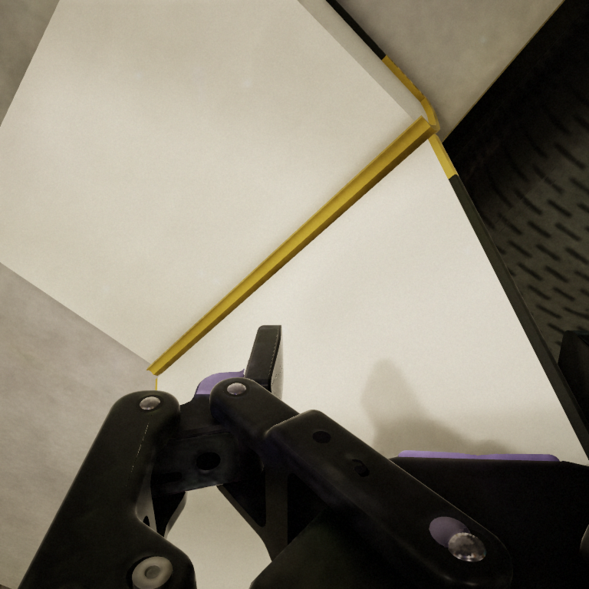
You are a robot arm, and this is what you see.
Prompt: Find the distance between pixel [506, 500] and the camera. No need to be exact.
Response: ~0.08 meters

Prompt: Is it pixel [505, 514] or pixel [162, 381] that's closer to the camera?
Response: Pixel [505, 514]

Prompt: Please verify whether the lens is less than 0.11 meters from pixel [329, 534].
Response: Yes

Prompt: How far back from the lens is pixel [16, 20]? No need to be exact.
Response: ~0.27 meters

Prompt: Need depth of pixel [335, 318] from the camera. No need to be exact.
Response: ~0.23 meters

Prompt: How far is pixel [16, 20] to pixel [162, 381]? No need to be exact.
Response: ~0.22 meters

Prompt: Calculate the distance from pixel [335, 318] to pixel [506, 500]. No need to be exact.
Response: ~0.15 meters

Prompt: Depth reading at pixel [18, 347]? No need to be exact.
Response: ~0.43 meters

